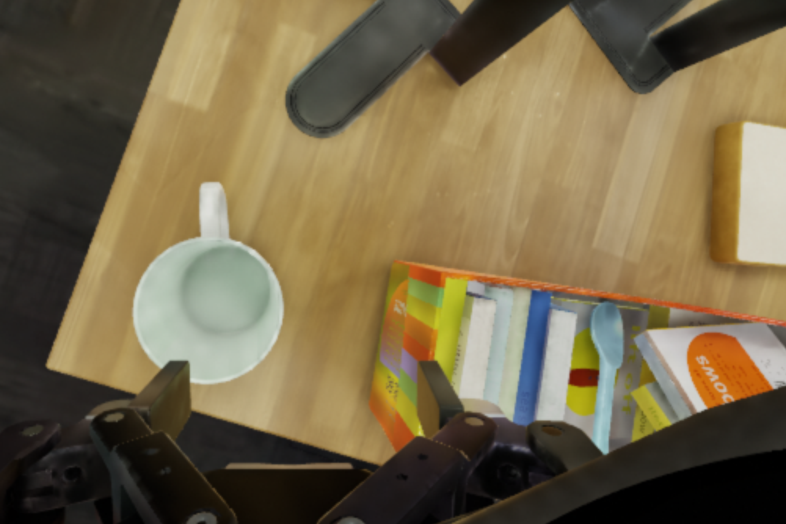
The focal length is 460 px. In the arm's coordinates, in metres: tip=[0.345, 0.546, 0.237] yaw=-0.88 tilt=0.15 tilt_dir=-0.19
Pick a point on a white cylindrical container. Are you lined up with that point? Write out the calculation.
White cylindrical container: pixel (189, 286)
Spot straight below the gripper: (292, 314)
Offset right in the picture: about -0.068 m
Offset up in the picture: about 0.021 m
Picture right, in the arm's axes = (cos(yaw), sin(yaw)) = (cos(-0.88), sin(-0.88)) = (0.637, -0.771)
Picture up, in the arm's axes = (-sin(yaw), cos(yaw)) = (0.771, 0.637)
Move = offset right * picture right + offset up * picture up = -0.068 * (0.637, -0.771) + 0.021 * (0.771, 0.637) = (-0.027, 0.066) m
New position = tip + move = (0.345, 0.546) + (-0.027, 0.066) = (0.318, 0.612) m
Distance to move = sqrt((-0.027)^2 + 0.066^2) = 0.071 m
Lined up (within 0.02 m)? 0.071 >= 0.02, so no
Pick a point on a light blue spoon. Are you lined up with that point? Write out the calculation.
Light blue spoon: pixel (603, 322)
Spot straight below the gripper: (292, 314)
Offset right in the picture: about 0.204 m
Offset up in the picture: about -0.004 m
Picture right, in the arm's axes = (cos(yaw), sin(yaw)) = (cos(-0.88), sin(-0.88)) = (0.637, -0.771)
Picture up, in the arm's axes = (-sin(yaw), cos(yaw)) = (0.771, 0.637)
Move = offset right * picture right + offset up * picture up = 0.204 * (0.637, -0.771) + (-0.004) * (0.771, 0.637) = (0.127, -0.160) m
New position = tip + move = (0.345, 0.546) + (0.127, -0.160) = (0.472, 0.386) m
Distance to move = sqrt(0.127^2 + (-0.160)^2) = 0.204 m
Lined up (within 0.02 m)? 0.204 >= 0.02, so no
